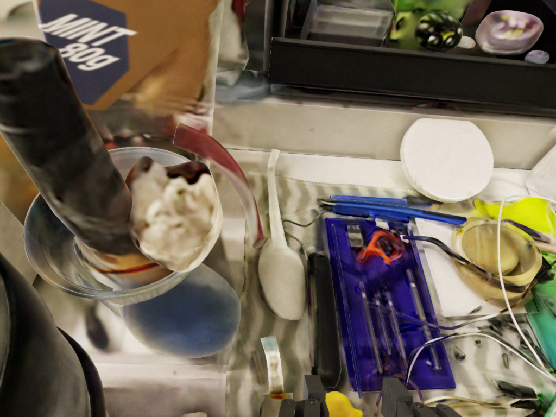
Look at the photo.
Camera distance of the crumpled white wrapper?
6.5 inches
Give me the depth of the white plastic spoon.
10.9 inches
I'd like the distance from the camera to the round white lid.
12.6 inches
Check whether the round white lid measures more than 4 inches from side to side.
no
